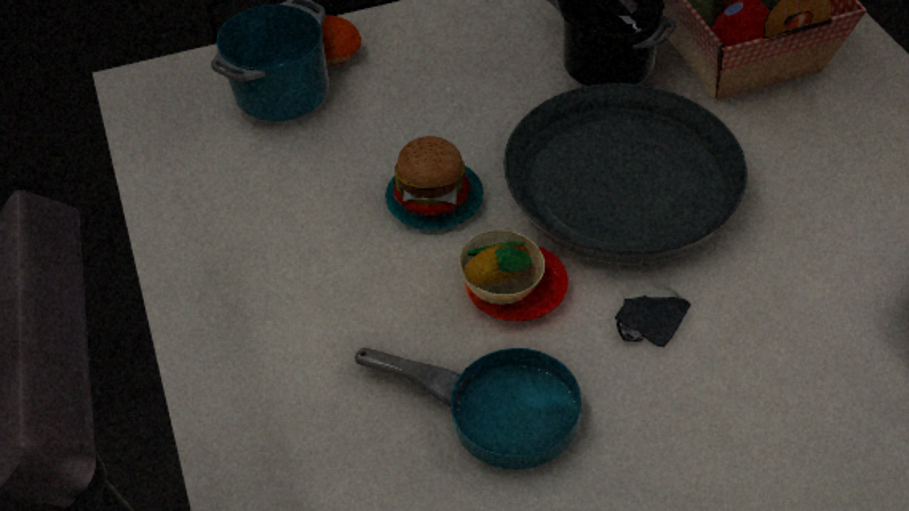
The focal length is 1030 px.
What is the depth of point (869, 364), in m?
0.944
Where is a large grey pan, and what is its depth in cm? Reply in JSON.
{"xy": [563, 168], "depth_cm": 109.3}
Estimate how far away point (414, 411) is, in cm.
91.6
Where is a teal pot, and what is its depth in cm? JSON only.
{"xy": [270, 72], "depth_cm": 108.7}
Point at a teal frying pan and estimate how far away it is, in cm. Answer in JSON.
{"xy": [515, 420], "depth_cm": 90.4}
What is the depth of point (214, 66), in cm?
108.3
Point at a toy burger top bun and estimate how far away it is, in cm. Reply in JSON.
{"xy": [420, 162], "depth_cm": 101.5}
